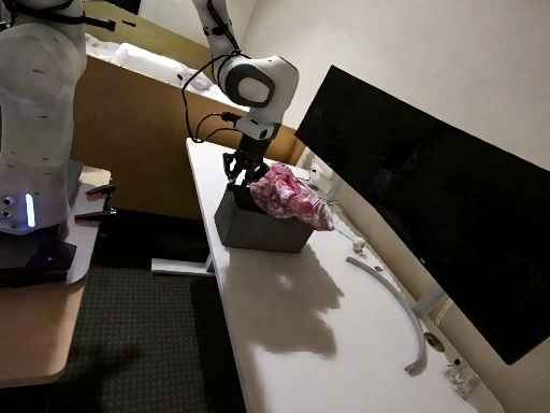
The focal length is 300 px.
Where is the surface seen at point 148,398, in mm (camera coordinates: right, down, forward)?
(-499, 758, 1188)

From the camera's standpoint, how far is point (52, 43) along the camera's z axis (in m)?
0.469

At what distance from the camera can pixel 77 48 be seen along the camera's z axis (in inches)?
21.85

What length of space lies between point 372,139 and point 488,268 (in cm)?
62.6

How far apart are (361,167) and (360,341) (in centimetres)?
66.4

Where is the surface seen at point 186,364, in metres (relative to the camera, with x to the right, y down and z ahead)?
(-0.401, 0.713, 1.362)

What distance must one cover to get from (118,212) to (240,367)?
5.679ft

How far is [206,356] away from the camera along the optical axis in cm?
143.2

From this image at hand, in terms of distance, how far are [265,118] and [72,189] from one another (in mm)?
536

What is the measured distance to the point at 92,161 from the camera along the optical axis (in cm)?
145.1

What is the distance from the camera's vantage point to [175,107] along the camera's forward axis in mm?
1430

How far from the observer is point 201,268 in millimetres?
1845

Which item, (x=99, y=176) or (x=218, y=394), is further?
(x=218, y=394)

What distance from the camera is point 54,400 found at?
106.1 centimetres

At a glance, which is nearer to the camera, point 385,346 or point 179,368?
point 385,346

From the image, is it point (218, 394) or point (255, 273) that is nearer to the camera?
point (255, 273)

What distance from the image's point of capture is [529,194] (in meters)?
0.681
